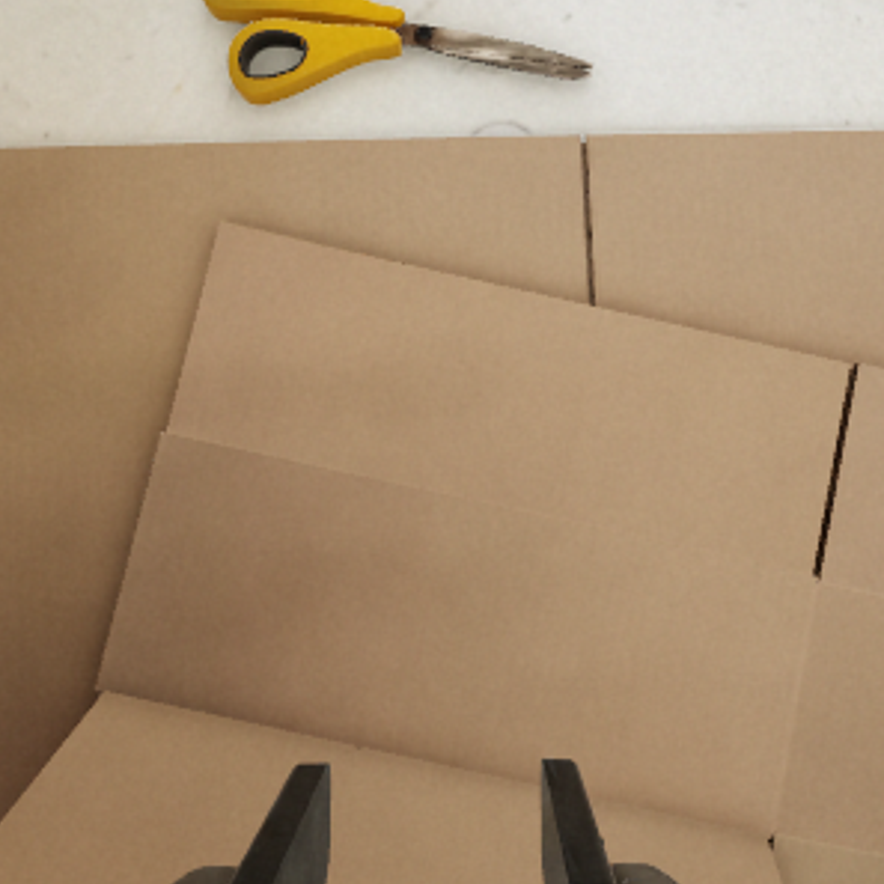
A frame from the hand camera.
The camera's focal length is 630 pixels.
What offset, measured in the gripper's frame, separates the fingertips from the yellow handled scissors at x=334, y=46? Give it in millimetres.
67 millimeters left; 280 millimeters up; 197 millimeters forward
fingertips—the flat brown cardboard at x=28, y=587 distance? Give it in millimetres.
around 296 millimeters
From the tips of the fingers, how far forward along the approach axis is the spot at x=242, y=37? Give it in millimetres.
around 195 millimeters
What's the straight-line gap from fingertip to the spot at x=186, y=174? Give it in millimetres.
around 325 millimeters
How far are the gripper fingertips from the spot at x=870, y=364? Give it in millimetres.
around 330 millimeters
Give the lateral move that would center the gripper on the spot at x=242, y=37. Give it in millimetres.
115 millimeters left
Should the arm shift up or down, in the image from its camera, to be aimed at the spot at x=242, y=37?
up
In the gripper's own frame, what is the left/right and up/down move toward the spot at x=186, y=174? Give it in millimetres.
145 millimeters left; 211 millimeters up
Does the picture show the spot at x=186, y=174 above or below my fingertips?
above
